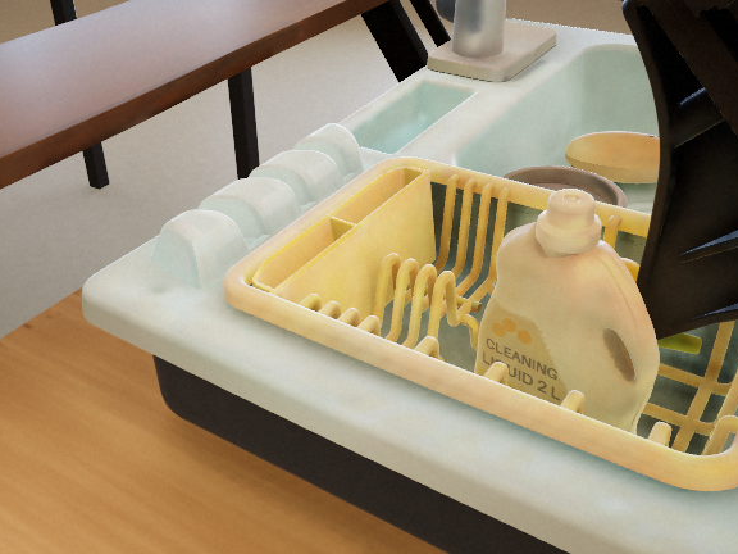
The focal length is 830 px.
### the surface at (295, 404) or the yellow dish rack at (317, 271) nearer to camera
the surface at (295, 404)

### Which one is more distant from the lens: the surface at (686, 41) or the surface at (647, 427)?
the surface at (647, 427)

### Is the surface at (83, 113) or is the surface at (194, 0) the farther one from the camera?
the surface at (194, 0)

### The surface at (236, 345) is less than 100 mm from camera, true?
nope

